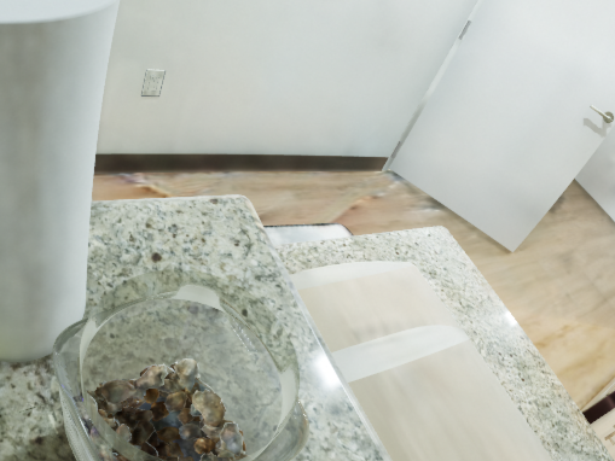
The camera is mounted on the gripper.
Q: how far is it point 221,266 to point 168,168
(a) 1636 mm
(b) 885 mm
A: (a) 1636 mm
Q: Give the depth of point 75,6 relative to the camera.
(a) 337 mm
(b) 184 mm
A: (b) 184 mm
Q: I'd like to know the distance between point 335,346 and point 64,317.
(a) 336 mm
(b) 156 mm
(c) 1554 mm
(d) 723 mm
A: (a) 336 mm
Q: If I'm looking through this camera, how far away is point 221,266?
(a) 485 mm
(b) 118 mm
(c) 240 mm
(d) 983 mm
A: (a) 485 mm
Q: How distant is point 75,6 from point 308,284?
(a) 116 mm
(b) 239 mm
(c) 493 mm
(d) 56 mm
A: (c) 493 mm
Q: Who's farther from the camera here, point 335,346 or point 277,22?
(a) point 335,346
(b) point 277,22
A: (b) point 277,22
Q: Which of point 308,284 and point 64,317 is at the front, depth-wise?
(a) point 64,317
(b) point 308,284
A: (a) point 64,317
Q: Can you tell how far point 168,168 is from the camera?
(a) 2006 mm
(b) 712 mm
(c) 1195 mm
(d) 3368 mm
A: (a) 2006 mm
